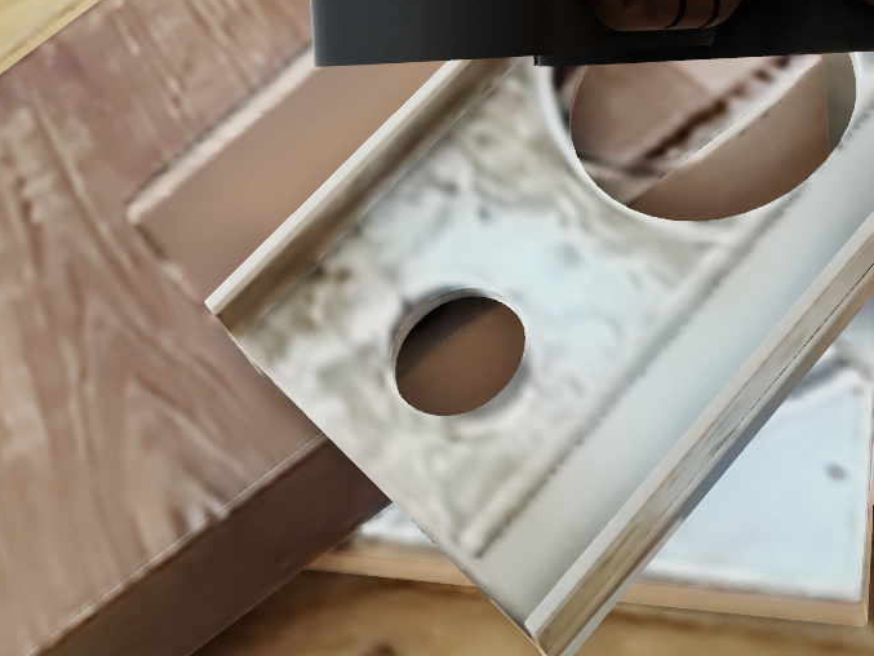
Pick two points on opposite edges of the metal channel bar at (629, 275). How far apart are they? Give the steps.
True size ≈ 6.2 cm
Endpoints: (430, 77), (771, 416)
Size in pixels = √((771 − 430)² + (416 − 77)²) = 481 px
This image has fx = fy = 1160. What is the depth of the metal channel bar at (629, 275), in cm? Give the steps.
Depth = focal length × true size / size in pixels = 1160 × 6.2 / 481 = 15.0 cm
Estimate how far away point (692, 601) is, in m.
0.167
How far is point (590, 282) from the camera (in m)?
0.151
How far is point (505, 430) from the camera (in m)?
0.144
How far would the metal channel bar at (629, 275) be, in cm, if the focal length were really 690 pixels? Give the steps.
Depth = focal length × true size / size in pixels = 690 × 6.2 / 481 = 8.9 cm
